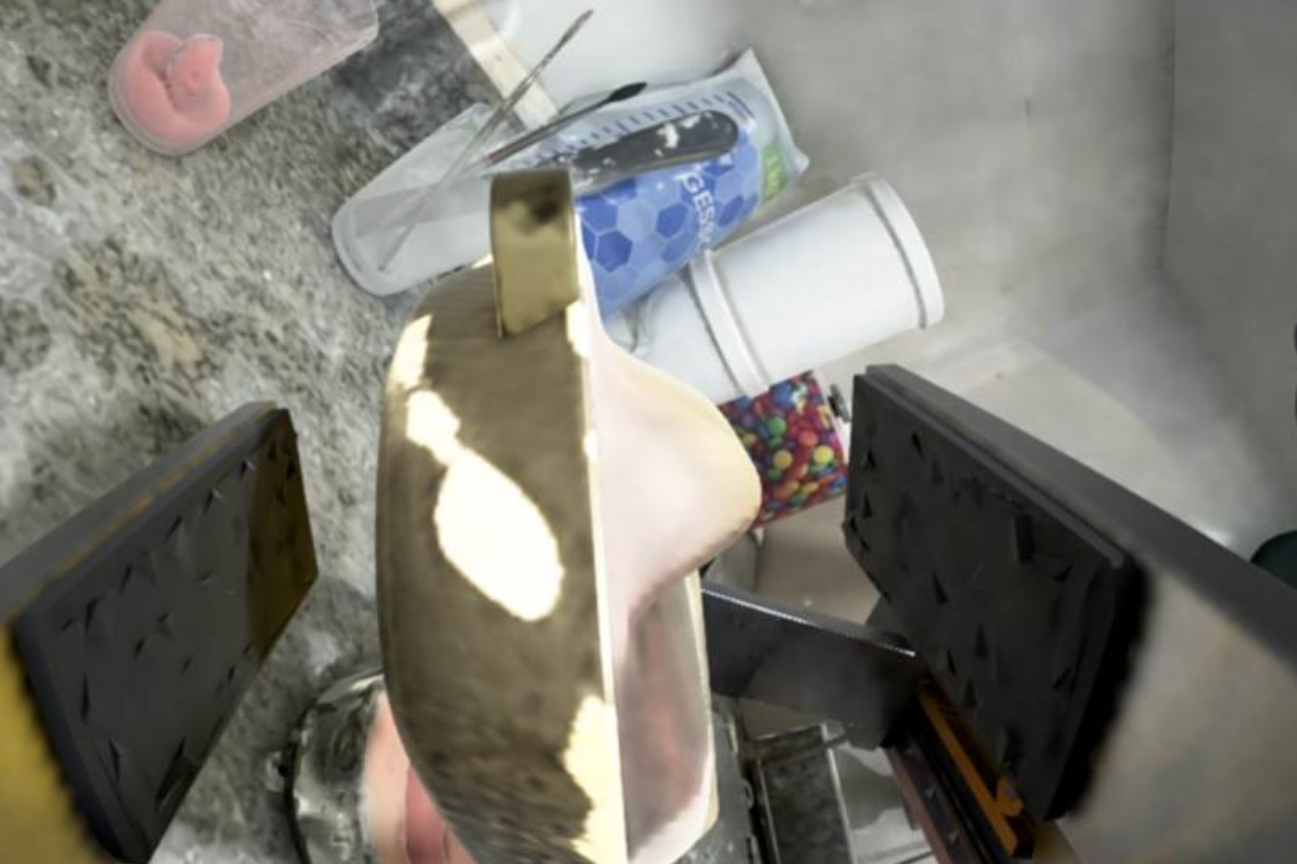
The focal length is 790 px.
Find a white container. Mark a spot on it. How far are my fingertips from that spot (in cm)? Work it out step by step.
Where the fingertips would meet: at (574, 479), depth: about 9.2 cm
White container: at (790, 267), depth: about 50.3 cm
Forward = object depth - fingertip depth = 50.3 - 9.2 = 41.1 cm
Right of the fingertips: about 13.3 cm
Down from the fingertips: about -10.9 cm
Total distance = sqrt(forward^2 + right^2 + down^2) = sqrt(41.1^2 + 13.3^2 + (-10.9)^2) = 44.6 cm
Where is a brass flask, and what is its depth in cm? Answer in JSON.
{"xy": [509, 398], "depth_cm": 5.8}
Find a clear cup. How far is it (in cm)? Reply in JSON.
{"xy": [270, 42], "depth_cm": 22.8}
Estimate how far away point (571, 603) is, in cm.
5.1
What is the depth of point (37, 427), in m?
0.18
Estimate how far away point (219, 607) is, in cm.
6.5
